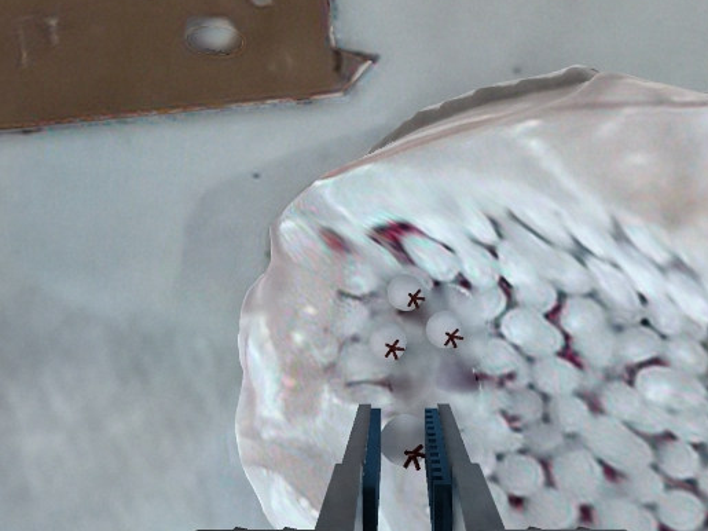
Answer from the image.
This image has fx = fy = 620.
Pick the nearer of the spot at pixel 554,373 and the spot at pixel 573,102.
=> spot at pixel 573,102
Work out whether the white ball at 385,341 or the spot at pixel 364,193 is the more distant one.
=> white ball at 385,341
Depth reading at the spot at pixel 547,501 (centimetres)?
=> 23.8
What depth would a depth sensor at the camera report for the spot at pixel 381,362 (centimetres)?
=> 24.4
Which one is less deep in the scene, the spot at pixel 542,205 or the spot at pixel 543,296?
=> spot at pixel 542,205
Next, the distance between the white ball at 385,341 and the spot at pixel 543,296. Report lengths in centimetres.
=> 6.4
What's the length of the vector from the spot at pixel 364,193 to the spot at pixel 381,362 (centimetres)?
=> 7.3
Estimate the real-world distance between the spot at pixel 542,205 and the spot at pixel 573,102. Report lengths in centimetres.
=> 3.4
